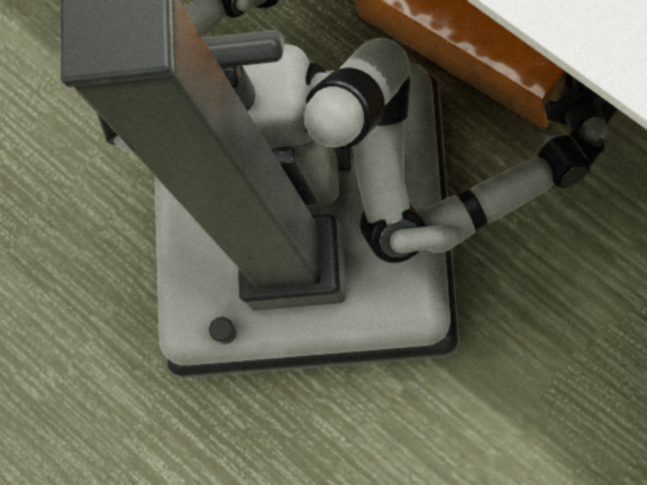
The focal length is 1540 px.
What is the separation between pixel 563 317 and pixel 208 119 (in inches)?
43.51

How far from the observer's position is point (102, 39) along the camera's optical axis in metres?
1.477

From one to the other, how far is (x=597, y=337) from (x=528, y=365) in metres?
0.123

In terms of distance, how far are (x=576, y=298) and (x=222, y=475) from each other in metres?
0.667

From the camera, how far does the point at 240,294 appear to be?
2383 millimetres

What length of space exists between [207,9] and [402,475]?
0.833m

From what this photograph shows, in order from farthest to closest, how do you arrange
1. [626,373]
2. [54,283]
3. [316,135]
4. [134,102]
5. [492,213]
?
1. [54,283]
2. [626,373]
3. [492,213]
4. [316,135]
5. [134,102]

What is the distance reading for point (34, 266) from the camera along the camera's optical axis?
107.91 inches

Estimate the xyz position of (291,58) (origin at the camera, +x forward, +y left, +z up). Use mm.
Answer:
(2072, 43, 248)

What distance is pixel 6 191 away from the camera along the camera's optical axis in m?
2.785

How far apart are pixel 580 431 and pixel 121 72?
4.298 feet

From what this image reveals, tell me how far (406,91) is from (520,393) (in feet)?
2.059

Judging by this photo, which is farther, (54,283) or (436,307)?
(54,283)

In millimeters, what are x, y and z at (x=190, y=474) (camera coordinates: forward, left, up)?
(2605, 226, -394)

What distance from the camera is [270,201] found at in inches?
77.76

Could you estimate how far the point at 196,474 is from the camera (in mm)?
2603

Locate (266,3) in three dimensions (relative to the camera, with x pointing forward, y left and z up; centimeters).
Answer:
(255.9, 9.5, 39.8)

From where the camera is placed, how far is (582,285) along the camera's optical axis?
101.60 inches

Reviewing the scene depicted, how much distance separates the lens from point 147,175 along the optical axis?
275.0 centimetres

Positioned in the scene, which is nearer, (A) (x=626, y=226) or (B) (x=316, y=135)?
(B) (x=316, y=135)

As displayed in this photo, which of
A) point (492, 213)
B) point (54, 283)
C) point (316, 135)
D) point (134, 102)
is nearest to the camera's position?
point (134, 102)

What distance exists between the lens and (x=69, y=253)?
2.737m

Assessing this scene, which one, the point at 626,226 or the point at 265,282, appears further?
the point at 626,226
